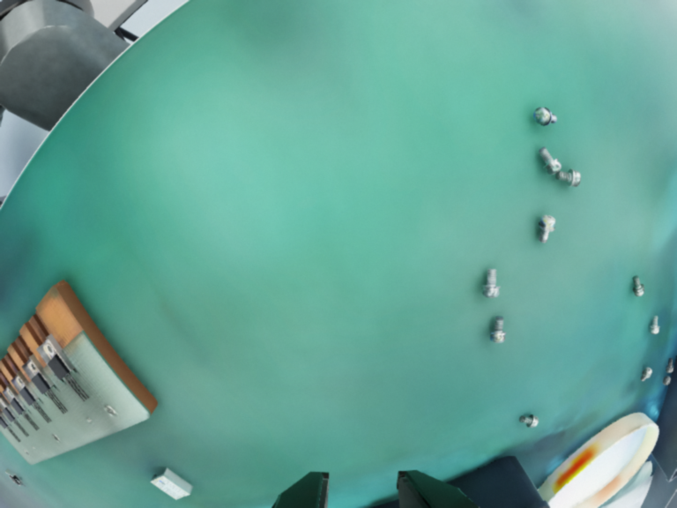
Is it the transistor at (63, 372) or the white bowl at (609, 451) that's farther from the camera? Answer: The white bowl
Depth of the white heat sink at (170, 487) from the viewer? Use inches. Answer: 4.5 inches
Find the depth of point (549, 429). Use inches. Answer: 4.5 inches
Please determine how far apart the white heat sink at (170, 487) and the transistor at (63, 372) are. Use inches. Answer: 3.0 inches
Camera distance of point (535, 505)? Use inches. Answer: 3.3 inches
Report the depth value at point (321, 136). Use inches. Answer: 3.2 inches
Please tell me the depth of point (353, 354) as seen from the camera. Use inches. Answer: 3.9 inches
